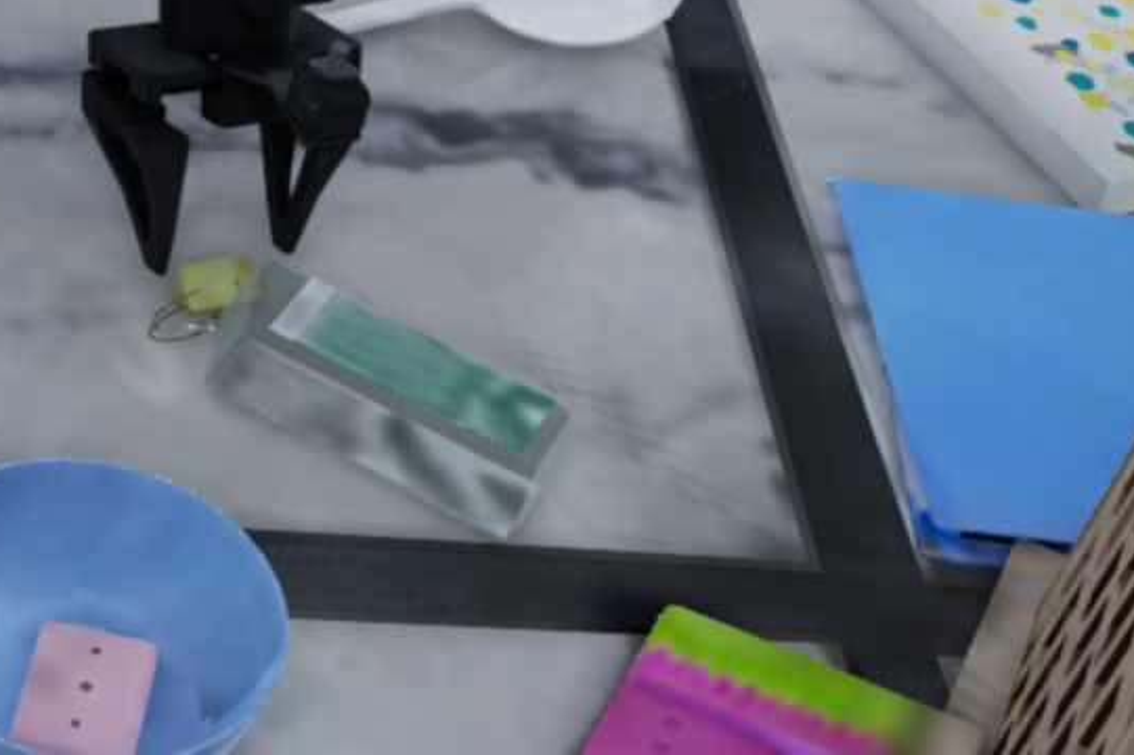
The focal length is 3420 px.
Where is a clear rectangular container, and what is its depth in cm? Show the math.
Position in the image: (336, 359)
Endpoints: (222, 315), (546, 479)
Size in pixels = sqrt((546 - 222)^2 + (479 - 315)^2) = 363 px
True size: about 15.1 cm
Distance = focal length * true size / size in pixels = 3420 * 15.1 / 363 = 142.3 cm
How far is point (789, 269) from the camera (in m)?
1.610
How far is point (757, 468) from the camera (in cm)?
149.8
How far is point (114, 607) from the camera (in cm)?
132.1
